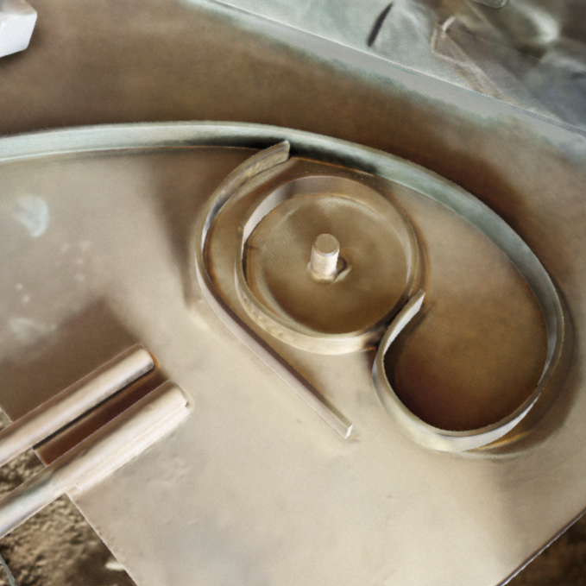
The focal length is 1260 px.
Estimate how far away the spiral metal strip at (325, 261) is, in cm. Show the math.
Real span ≈ 10.0 cm
Endpoints: (235, 252), (416, 272)
Apparent span = √((416 − 235)² + (272 − 252)²) = 182 px
Depth = focal length × real span ÷ apparent span = 1260 × 10.0 ÷ 182 = 69.2 cm
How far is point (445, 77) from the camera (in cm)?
73.6
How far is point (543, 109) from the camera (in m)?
0.730
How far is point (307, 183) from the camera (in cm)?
72.1
